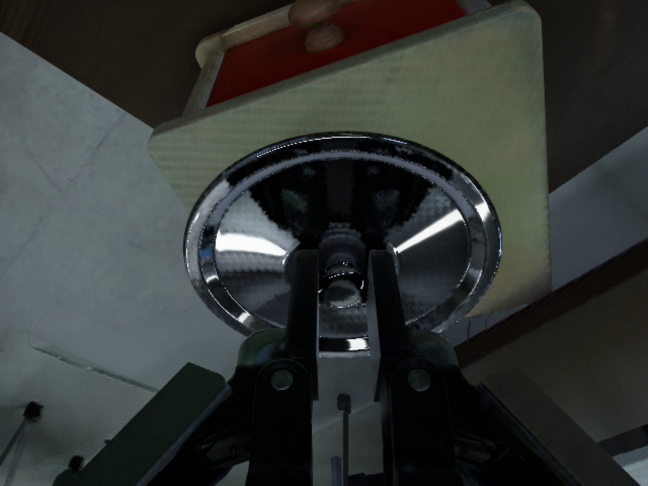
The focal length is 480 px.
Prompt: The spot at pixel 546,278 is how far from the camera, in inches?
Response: 9.3 inches.

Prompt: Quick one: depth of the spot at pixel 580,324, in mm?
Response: 234 millimetres.

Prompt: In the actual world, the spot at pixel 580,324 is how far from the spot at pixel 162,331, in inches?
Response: 61.1 inches.

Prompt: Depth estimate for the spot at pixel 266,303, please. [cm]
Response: 16.5 centimetres.

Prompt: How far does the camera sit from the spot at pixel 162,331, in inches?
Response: 63.4 inches.

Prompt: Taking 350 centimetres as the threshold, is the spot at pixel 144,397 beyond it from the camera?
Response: No.

